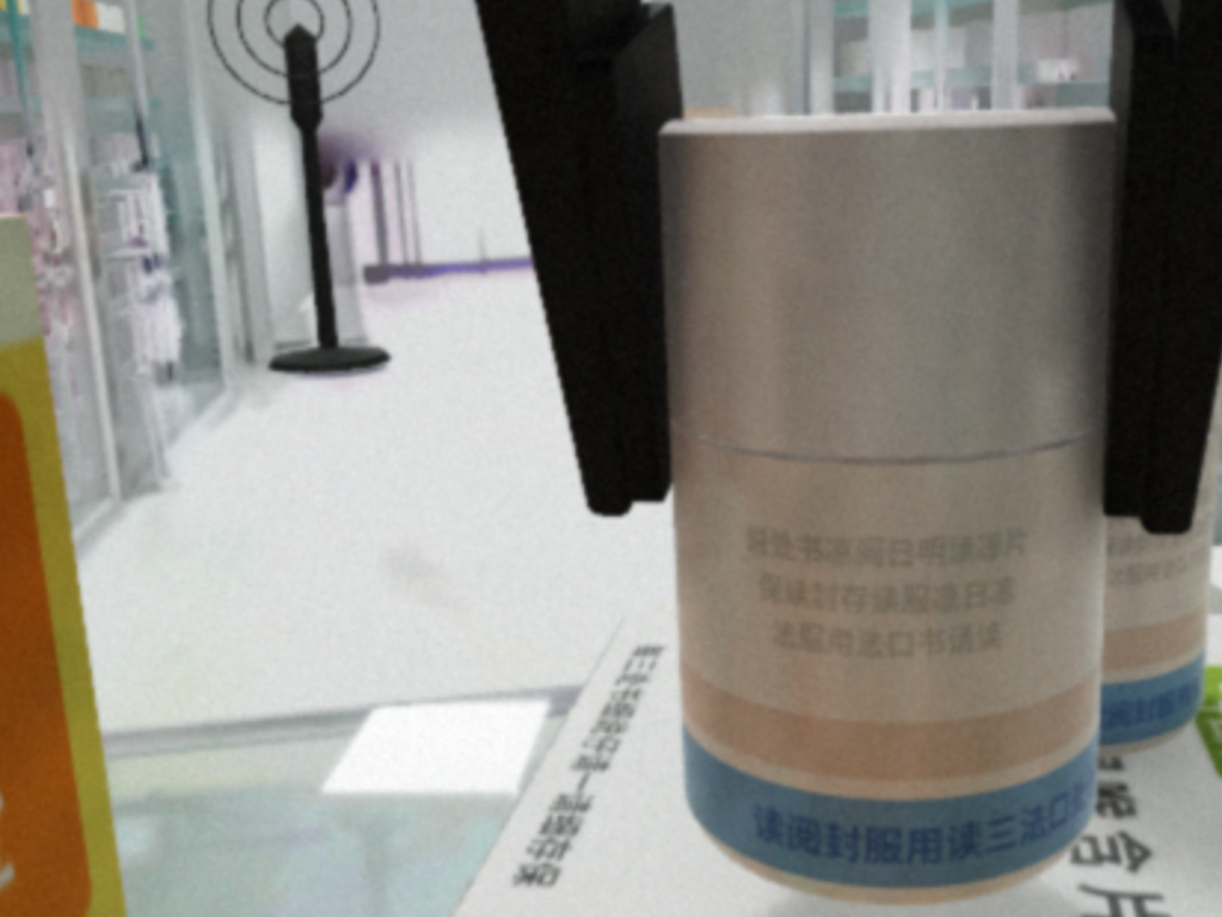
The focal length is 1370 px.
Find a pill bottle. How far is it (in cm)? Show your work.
Position in the image: (938, 681)
Edges: (679, 661), (1100, 664)
Size in the image = √((1100 − 679)² + (664 − 661)²) = 421 px
Actual size ≈ 3.7 cm
Depth = focal length × actual size / size in the image = 1370 × 3.7 / 421 = 12.0 cm
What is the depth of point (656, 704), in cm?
19.2
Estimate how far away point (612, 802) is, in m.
0.165
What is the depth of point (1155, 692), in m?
0.170
